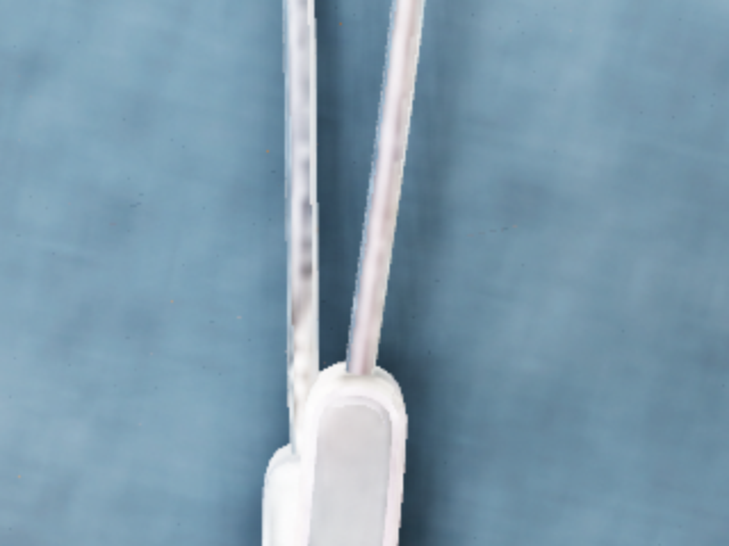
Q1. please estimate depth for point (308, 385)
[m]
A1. It's about 0.210 m away.

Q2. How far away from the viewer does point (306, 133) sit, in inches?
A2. Somewhere near 8.0 in.

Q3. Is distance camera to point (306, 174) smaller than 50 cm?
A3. yes

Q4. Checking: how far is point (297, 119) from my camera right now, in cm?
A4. That's 20.4 cm.

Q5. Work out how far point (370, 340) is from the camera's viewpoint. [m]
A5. Its depth is about 0.206 m.

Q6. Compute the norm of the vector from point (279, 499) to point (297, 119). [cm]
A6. Around 4.8 cm, point to point.

